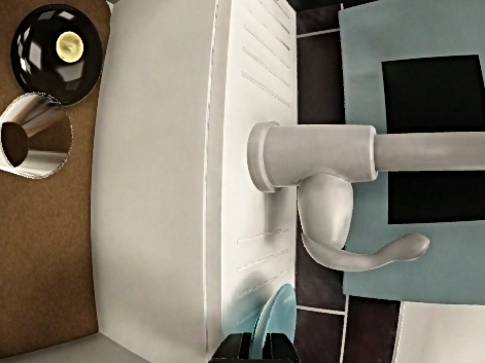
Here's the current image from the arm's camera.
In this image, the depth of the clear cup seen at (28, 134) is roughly 16.6 centimetres.
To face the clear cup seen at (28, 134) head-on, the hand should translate 16.4 centimetres to the left and 13.1 centimetres up.
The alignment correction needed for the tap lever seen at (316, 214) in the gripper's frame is 3.4 centimetres to the right and 8.0 centimetres up.
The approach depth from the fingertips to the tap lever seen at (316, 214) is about 1.8 centimetres.
